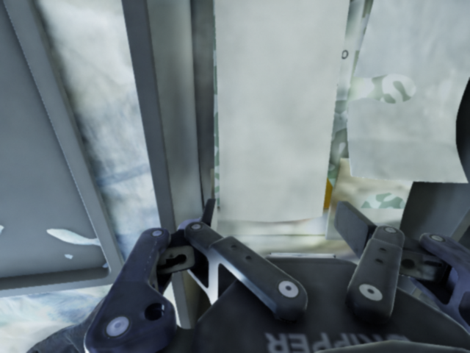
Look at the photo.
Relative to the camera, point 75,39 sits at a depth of 17.4 centimeters.
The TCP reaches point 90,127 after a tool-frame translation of 17.4 centimeters to the left, 5.4 centimeters up and 6.2 centimeters forward.
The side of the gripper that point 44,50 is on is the left.
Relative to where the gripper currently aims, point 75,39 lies 16.1 centimeters to the left and 12.6 centimeters up.
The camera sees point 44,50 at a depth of 16.5 centimeters.
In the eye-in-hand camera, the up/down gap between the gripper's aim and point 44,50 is 11.5 centimeters up.
